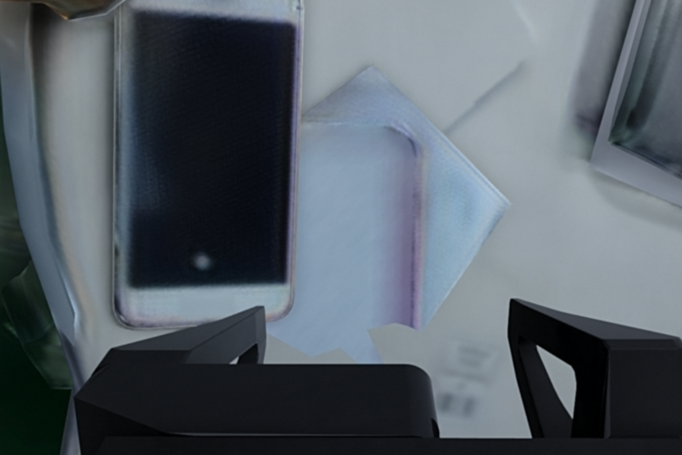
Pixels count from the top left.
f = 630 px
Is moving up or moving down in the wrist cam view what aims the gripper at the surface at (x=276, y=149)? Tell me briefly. I'd say up.
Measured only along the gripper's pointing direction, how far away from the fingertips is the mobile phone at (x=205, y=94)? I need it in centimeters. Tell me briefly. 9.3 cm from the fingertips.
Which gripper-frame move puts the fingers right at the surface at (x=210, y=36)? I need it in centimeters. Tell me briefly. Move 7.7 cm left, 8.5 cm up and 9.9 cm forward.
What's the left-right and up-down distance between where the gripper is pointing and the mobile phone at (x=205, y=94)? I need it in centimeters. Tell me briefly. That's 8.0 cm left and 6.0 cm up.
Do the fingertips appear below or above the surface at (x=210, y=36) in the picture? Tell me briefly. The fingertips appear below the surface at (x=210, y=36) in the picture.
